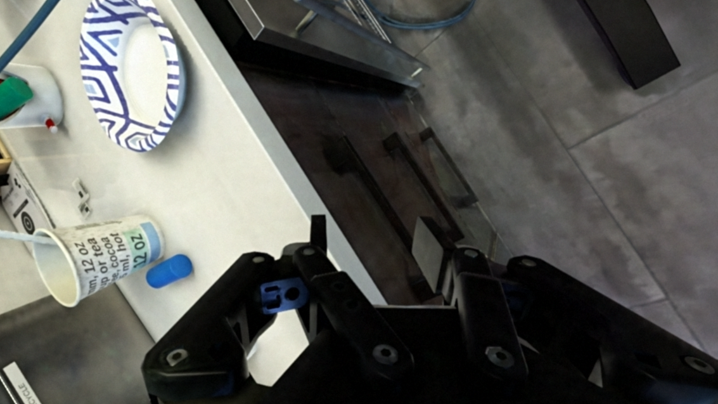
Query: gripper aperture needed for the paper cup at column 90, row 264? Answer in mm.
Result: 74 millimetres
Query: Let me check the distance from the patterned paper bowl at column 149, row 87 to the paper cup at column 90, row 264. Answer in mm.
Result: 197 millimetres
